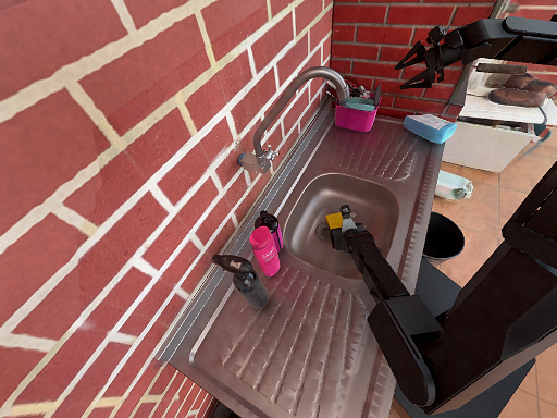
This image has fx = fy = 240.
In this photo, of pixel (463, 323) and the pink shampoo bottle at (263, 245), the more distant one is the pink shampoo bottle at (263, 245).
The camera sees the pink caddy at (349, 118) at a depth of 103 cm.
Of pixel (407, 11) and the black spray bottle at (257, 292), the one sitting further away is pixel (407, 11).
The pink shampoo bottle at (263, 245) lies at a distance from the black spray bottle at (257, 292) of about 11 cm.
